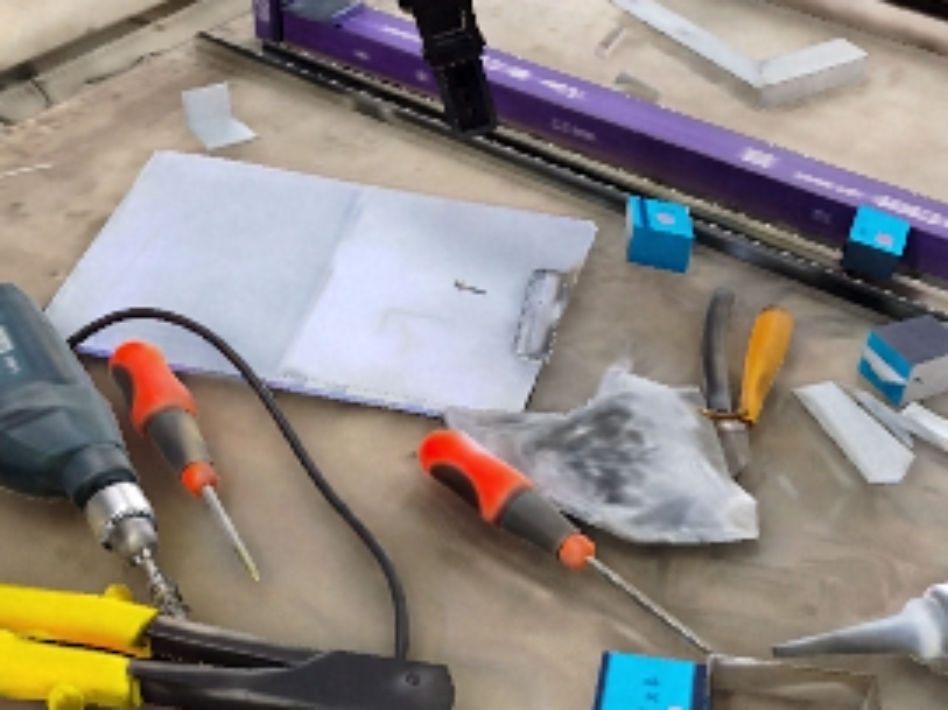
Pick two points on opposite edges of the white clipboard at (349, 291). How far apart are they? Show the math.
Physical span ≈ 30.2 cm
Edges: (91, 247), (556, 327)
Span in the image = √((556 - 91)² + (327 - 247)²) = 472 px
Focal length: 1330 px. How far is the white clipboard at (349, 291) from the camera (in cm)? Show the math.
Depth = focal length × physical span / span in the image = 1330 × 30.2 / 472 = 85.1 cm
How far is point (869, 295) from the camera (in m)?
0.921
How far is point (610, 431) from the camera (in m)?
0.765
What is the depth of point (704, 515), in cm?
73.0
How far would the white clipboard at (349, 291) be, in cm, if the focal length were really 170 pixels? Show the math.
Depth = focal length × physical span / span in the image = 170 × 30.2 / 472 = 10.9 cm
